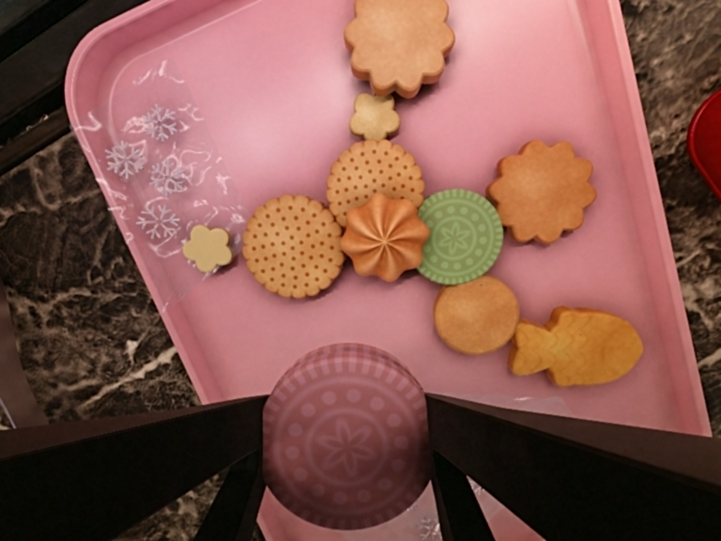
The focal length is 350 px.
To center on the flower cookie at <398, 44>, the arm must translate right.
To center on the fish shaped cookie at <605, 337>, the arm must translate right.
To center on the clear wrapper at <207, 207>, the arm must translate left.
To center on the swirl cookie at <391, 224>, the arm must translate right.
To center on the round cookie at <277, 228>, the arm must translate left.
To center on the green round cookie at <452, 245>, the arm must translate right.
